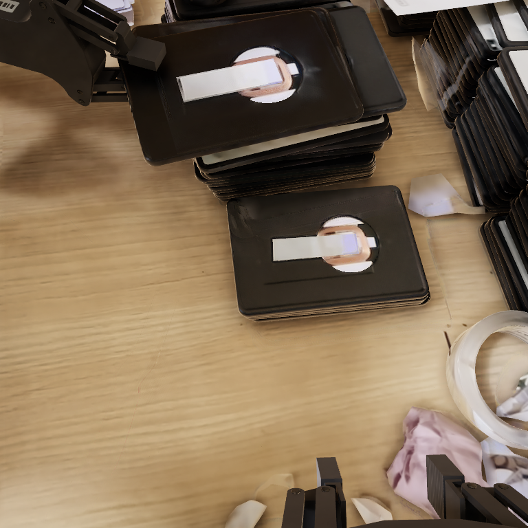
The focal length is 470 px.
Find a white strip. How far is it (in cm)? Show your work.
Pixel: (190, 86)
Endpoints: (180, 89), (277, 69)
Span in the image = √((277 - 180)² + (89 - 69)²) = 99 px
Actual span ≈ 6.9 cm
Distance = focal length × actual span / span in the image = 470 × 6.9 / 99 = 32.8 cm
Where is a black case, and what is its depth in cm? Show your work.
Pixel: (315, 238)
Endpoints: (232, 258), (414, 238)
Span in the image = √((414 - 232)² + (258 - 238)²) = 183 px
Actual span ≈ 15.1 cm
Distance = focal length × actual span / span in the image = 470 × 15.1 / 183 = 38.8 cm
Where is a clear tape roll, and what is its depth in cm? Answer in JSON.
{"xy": [469, 406], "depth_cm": 34.2}
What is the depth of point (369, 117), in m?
0.35
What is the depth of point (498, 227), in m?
0.41
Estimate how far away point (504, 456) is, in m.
0.35
